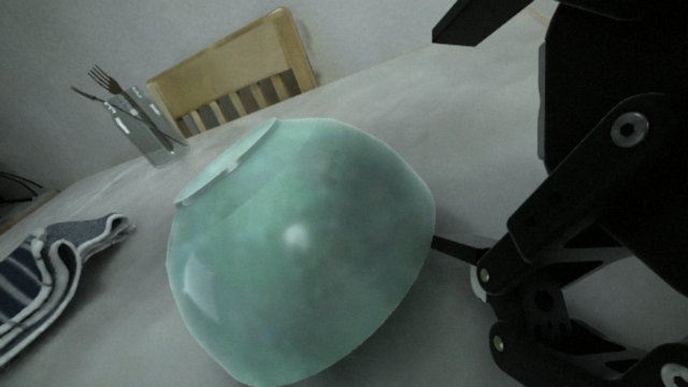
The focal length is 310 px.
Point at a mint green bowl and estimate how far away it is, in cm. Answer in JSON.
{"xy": [328, 225], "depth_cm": 11.0}
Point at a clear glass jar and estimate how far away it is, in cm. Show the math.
Position in the image: (139, 106)
Opposite edges: (130, 141), (163, 111)
Apparent size = √((163 - 130)² + (141 - 111)²) = 45 px
Real size ≈ 7.6 cm
Depth = focal length · real size / apparent size = 310 · 7.6 / 45 = 52.4 cm
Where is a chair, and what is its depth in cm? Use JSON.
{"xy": [208, 77], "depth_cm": 68.7}
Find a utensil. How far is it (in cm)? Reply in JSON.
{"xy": [113, 84], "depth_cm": 49.1}
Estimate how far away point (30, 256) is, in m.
0.345
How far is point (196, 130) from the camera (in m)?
0.944
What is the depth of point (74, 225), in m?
0.405
